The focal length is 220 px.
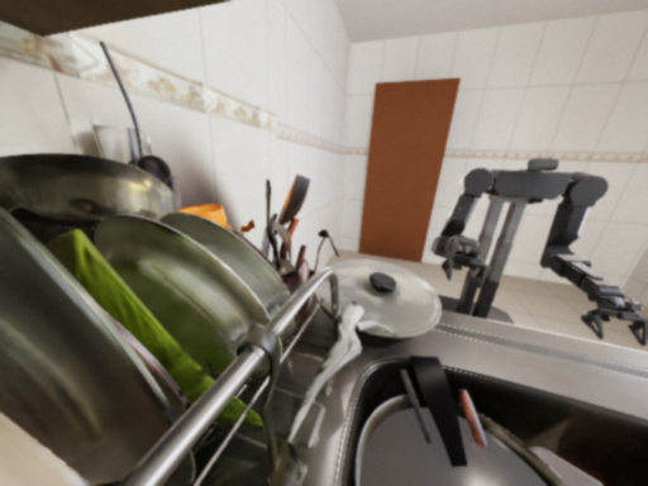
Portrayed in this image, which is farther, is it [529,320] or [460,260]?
[529,320]

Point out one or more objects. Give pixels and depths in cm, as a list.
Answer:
- dark utensil handle (430, 371): 35.6 cm
- metal dish rack (172, 454): 9.1 cm
- white cloth (342, 357): 29.5 cm

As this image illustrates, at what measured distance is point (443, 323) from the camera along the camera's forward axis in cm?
45.9

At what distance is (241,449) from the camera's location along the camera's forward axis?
0.813 feet

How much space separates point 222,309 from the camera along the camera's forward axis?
198 mm

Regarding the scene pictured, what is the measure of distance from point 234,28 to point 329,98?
1.473 meters

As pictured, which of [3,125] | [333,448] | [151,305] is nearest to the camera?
[151,305]

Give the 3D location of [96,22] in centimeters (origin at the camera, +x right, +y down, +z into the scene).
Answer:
(-34.1, -33.2, 32.4)

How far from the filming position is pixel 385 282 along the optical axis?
0.403 metres

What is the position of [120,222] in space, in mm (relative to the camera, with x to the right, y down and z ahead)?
(-188, -19, 200)

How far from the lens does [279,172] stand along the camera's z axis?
1342mm

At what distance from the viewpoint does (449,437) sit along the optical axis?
290 millimetres

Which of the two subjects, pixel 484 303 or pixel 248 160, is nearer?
pixel 248 160

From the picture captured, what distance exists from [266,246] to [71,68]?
1.626ft

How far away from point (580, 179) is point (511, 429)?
1.096 m

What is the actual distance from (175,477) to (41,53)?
665mm

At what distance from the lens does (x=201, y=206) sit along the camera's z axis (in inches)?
20.94

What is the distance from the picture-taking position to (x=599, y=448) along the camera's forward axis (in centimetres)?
33.0
